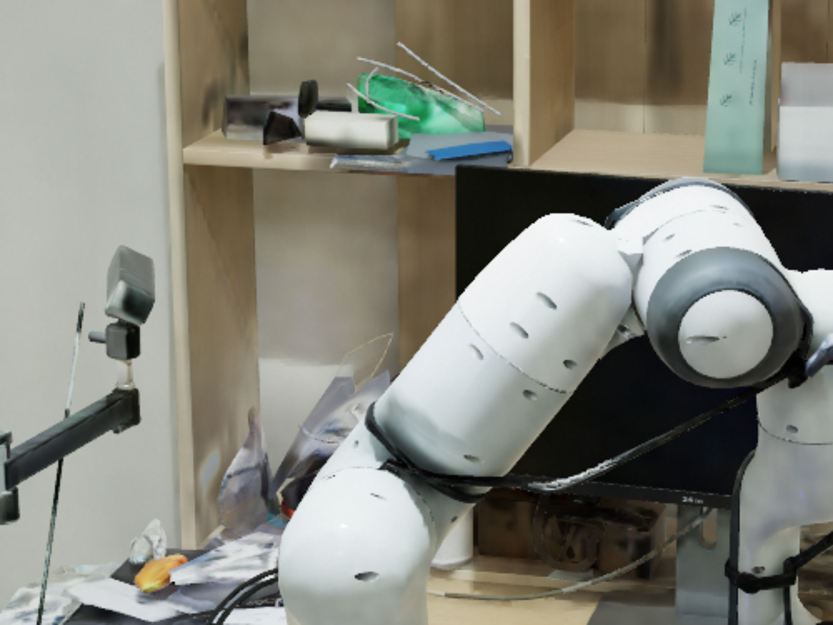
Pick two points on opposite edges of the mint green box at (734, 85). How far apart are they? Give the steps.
Physical size ≈ 5.9 cm
Edge pixels: (709, 85), (764, 87)
Apparent size = sqrt((764 - 709)^2 + (87 - 85)^2) = 55 px
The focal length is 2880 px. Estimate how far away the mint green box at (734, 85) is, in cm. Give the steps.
Depth = focal length * physical size / apparent size = 2880 * 5.9 / 55 = 308.9 cm
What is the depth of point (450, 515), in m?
2.21
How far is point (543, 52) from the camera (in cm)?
318.5
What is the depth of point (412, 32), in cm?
337.9
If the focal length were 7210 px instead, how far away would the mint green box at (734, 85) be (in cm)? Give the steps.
Depth = focal length * physical size / apparent size = 7210 * 5.9 / 55 = 773.4 cm
